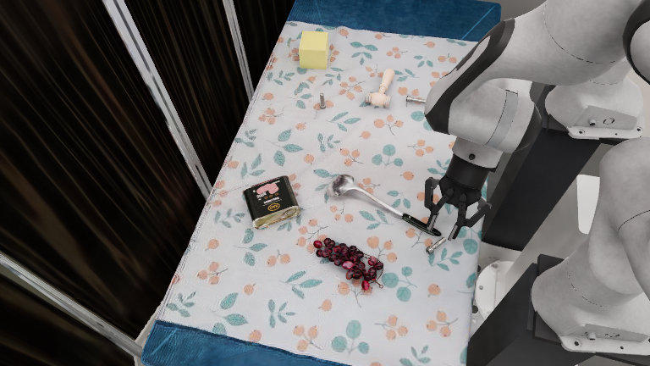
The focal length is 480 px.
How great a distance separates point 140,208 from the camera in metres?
1.311

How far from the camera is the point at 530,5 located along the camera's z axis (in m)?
2.380

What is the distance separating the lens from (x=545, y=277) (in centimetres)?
91.9

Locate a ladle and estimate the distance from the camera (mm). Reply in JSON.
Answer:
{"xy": [338, 185], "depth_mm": 1058}

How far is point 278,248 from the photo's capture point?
3.387ft

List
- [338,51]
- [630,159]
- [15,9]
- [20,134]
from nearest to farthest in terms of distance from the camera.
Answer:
[630,159] → [15,9] → [20,134] → [338,51]

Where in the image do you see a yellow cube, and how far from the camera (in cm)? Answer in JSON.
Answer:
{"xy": [310, 59], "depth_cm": 127.5}

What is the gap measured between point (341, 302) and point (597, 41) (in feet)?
2.114

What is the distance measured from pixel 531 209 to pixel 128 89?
1174mm

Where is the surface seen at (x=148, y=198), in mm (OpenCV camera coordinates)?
(-482, 43, 1324)

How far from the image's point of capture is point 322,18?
4.633 feet

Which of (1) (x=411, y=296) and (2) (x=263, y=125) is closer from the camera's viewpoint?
(1) (x=411, y=296)

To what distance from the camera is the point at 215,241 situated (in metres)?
1.045

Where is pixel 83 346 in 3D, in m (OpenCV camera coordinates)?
(-0.592, 0.399, 1.186)

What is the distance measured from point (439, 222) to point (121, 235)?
819 millimetres

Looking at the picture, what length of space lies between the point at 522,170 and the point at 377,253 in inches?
22.20

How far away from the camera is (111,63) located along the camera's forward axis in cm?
102.9

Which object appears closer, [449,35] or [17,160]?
[17,160]

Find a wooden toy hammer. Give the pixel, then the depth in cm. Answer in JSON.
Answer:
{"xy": [379, 101], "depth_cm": 119.8}

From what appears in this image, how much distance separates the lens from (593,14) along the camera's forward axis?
493 millimetres

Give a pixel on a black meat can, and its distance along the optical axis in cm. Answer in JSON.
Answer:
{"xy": [282, 207], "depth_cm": 103.6}
